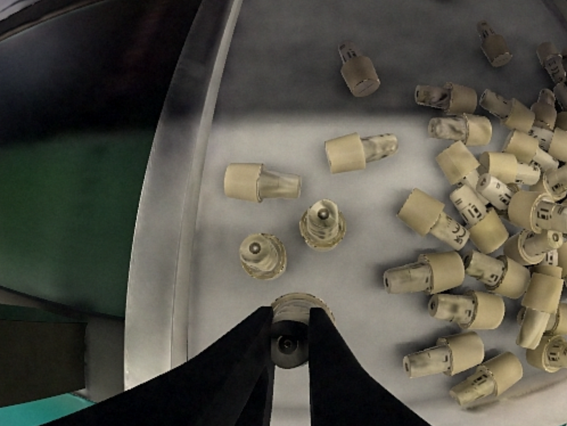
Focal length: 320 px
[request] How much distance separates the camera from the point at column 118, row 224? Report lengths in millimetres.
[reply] about 210 mm
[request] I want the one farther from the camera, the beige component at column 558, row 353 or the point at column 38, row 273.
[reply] the point at column 38, row 273
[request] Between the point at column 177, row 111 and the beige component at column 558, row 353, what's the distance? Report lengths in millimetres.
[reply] about 260 mm
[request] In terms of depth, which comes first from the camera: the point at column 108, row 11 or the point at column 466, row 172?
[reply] the point at column 466, row 172
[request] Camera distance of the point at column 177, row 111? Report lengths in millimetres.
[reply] about 185 mm
